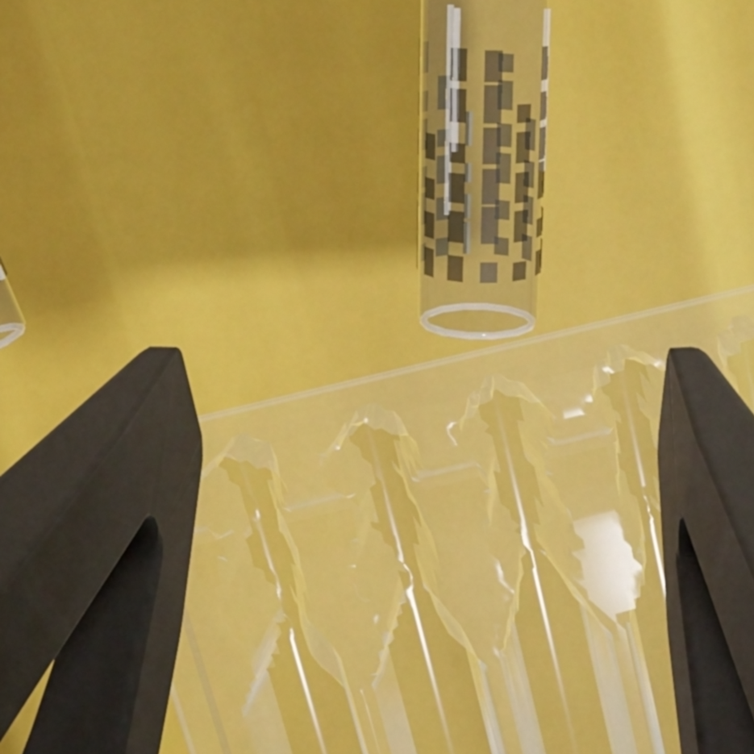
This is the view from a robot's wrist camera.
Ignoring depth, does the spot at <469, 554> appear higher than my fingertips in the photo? no
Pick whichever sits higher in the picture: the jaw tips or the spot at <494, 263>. the spot at <494, 263>
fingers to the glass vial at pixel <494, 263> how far about 1.9 inches
